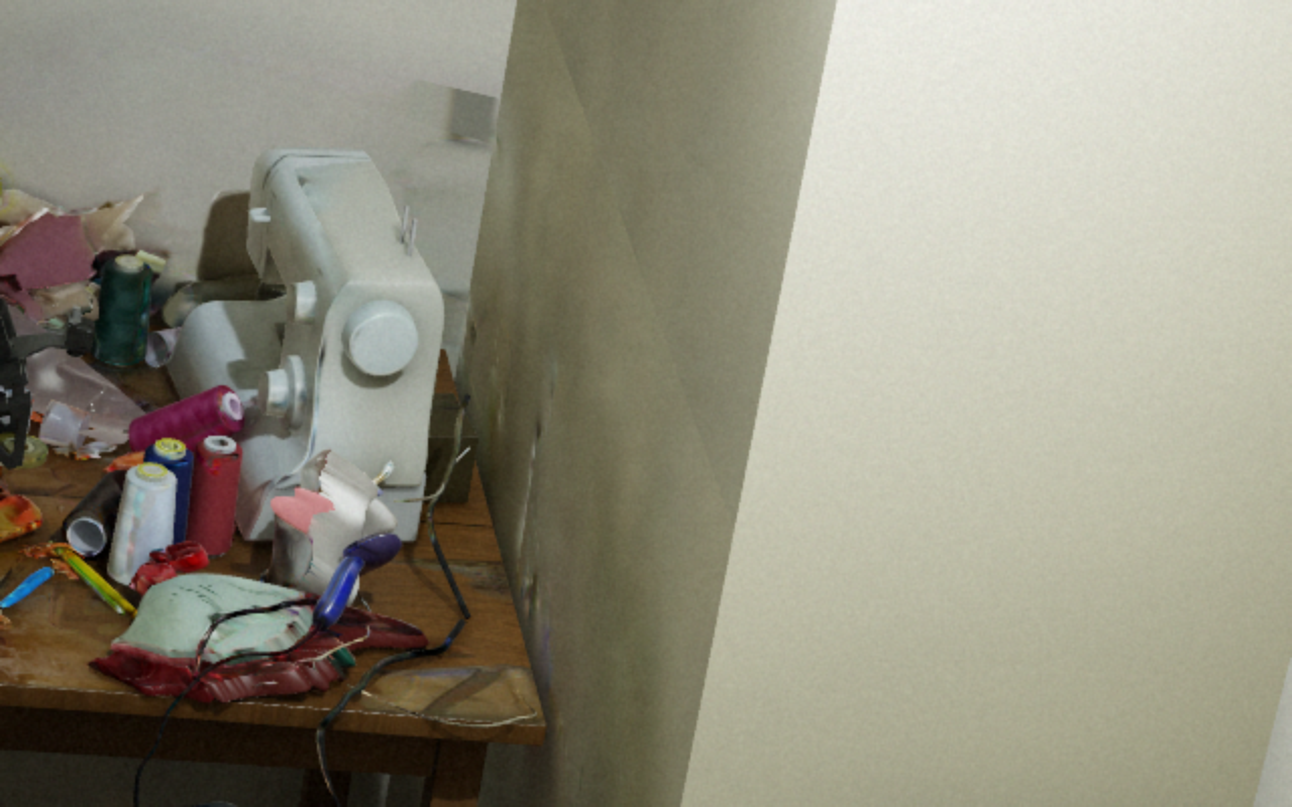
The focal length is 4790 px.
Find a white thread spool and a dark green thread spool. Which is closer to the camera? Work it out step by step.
White thread spool: pixel (142, 497), depth ≈ 441.2 cm
Dark green thread spool: pixel (116, 343), depth ≈ 485.7 cm
Comparison: 441.2 < 485.7
Closer to the camera: white thread spool
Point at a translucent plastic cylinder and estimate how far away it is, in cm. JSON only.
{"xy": [55, 432], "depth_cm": 467.0}
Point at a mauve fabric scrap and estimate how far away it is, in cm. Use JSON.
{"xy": [55, 247], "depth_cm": 483.4}
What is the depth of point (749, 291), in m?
3.77
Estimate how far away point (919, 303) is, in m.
3.69
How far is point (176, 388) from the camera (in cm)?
483.6
